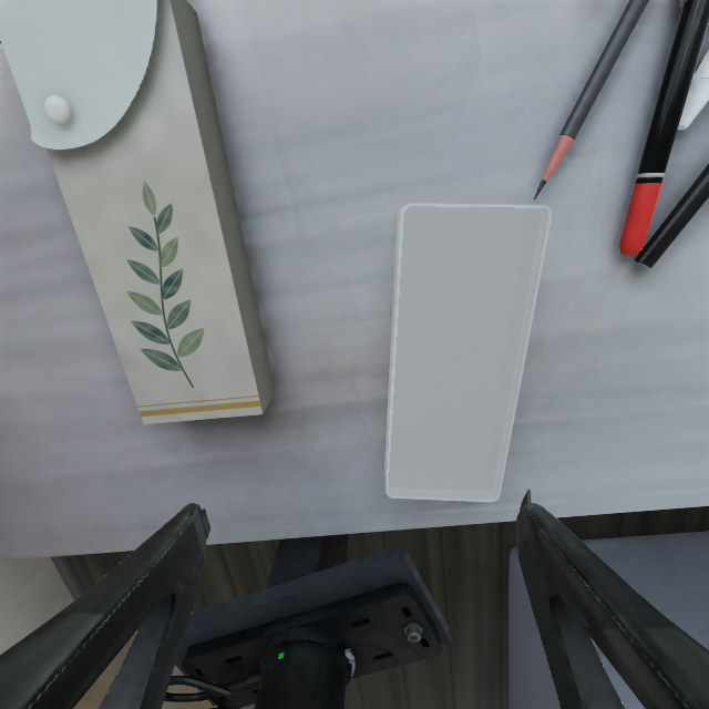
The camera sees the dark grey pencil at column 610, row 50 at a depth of 15.8 cm.
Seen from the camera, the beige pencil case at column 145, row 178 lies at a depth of 16.2 cm.
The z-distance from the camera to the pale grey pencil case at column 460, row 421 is 20.2 cm.
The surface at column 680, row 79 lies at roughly 15.6 cm from the camera.
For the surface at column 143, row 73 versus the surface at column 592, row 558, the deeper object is the surface at column 143, row 73.
